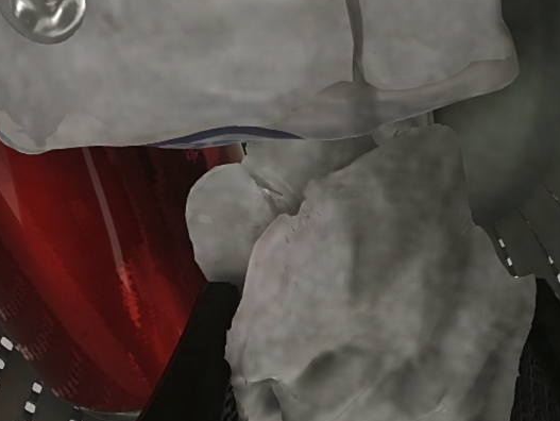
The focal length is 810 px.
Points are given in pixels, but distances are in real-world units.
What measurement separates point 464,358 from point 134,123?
0.194 ft

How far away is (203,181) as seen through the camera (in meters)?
0.105

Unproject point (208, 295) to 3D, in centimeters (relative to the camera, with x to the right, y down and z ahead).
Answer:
(-1.0, 1.1, 11.0)

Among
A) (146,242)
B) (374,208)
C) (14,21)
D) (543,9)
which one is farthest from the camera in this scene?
(543,9)

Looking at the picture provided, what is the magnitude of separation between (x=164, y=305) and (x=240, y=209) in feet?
0.135

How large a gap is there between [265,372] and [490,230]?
0.375 feet

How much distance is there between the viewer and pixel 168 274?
0.456ft

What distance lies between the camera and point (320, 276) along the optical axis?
0.085 meters

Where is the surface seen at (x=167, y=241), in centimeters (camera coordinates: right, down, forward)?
(-1.9, 0.5, 13.6)

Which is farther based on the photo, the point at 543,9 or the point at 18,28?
the point at 543,9

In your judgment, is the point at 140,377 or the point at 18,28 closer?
the point at 18,28

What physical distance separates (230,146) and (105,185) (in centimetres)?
2.8

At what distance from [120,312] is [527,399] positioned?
2.74 inches

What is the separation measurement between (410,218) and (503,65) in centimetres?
3.6

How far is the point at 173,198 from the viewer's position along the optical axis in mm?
134

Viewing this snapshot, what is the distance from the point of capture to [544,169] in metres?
0.182

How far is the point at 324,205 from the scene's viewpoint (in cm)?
8.4

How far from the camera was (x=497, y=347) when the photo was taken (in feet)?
0.346

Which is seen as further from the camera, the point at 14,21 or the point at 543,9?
the point at 543,9

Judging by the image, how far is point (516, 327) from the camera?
0.099 m

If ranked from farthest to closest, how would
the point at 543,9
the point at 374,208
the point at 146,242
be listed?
the point at 543,9
the point at 146,242
the point at 374,208

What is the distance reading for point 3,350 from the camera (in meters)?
0.181

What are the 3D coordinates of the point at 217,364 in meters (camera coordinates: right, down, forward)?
(-0.007, 0.018, 0.097)
